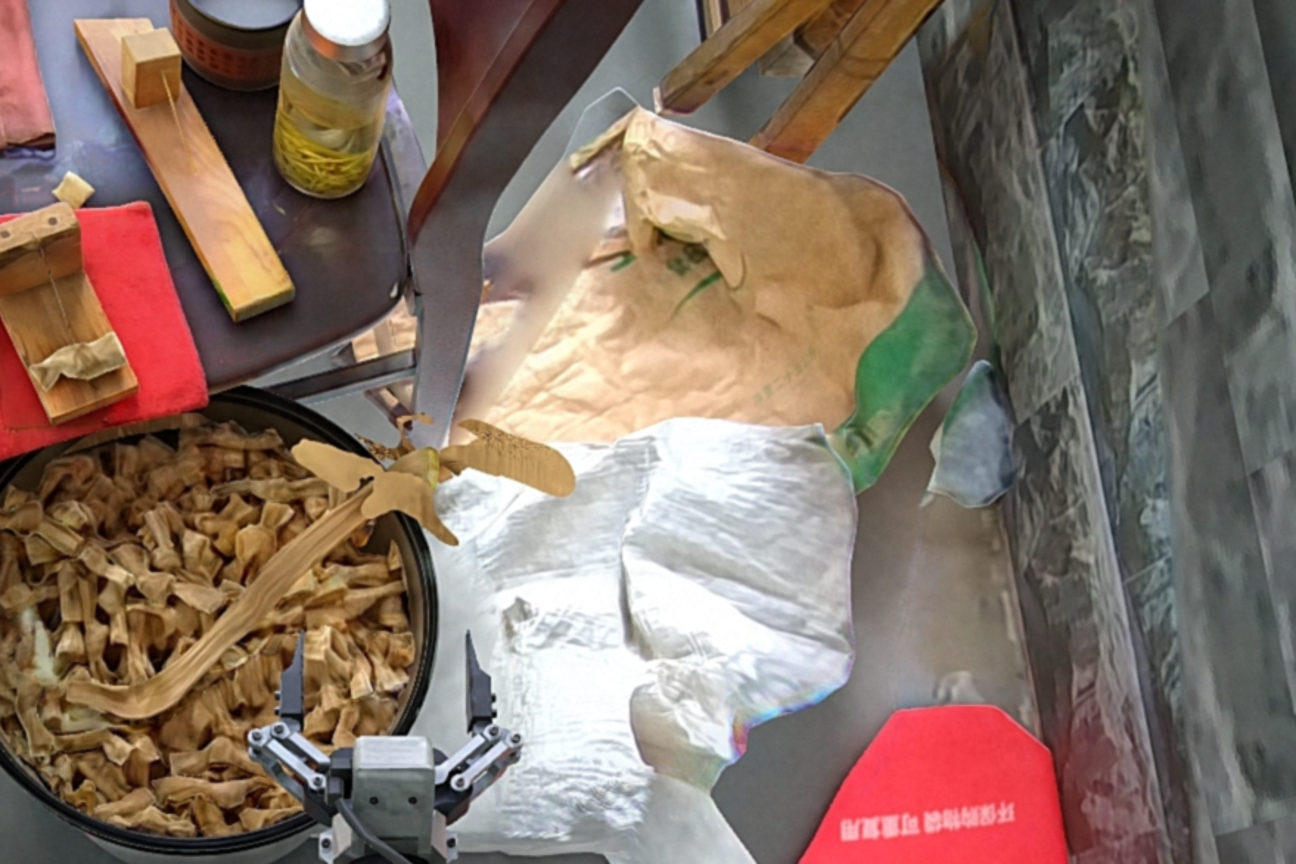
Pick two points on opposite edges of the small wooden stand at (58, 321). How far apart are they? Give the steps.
Real size ≈ 12.8 cm
Endpoints: (19, 216), (92, 411)
Apparent size = √((92 - 19)² + (411 - 216)²) = 208 px
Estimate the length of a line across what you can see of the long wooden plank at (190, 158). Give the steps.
Real size ≈ 23.1 cm
Endpoints: (115, 19), (271, 308)
Apparent size = √((271 - 115)² + (308 - 19)²) = 328 px
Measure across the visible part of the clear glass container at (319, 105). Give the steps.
Real size ≈ 6.9 cm
Endpoints: (278, 98), (384, 117)
Apparent size = √((384 - 278)² + (117 - 98)²) = 108 px
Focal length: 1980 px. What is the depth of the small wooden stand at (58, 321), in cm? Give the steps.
Distance from the camera = focal length × real size / apparent size = 1980 × 12.8 / 208 = 121.8 cm
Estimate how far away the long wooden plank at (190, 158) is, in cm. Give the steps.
Distance from the camera = focal length × real size / apparent size = 1980 × 23.1 / 328 = 139.4 cm
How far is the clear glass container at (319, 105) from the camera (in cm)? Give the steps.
Distance from the camera = focal length × real size / apparent size = 1980 × 6.9 / 108 = 126.5 cm
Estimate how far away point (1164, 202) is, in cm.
156.2
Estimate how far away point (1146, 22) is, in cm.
156.6
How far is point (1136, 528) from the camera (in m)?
1.653
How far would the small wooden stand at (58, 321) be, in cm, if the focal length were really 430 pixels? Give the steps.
Distance from the camera = focal length × real size / apparent size = 430 × 12.8 / 208 = 26.5 cm
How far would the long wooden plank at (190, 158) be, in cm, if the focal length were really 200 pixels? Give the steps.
Distance from the camera = focal length × real size / apparent size = 200 × 23.1 / 328 = 14.1 cm
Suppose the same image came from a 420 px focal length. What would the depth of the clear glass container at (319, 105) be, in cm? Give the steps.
Distance from the camera = focal length × real size / apparent size = 420 × 6.9 / 108 = 26.8 cm
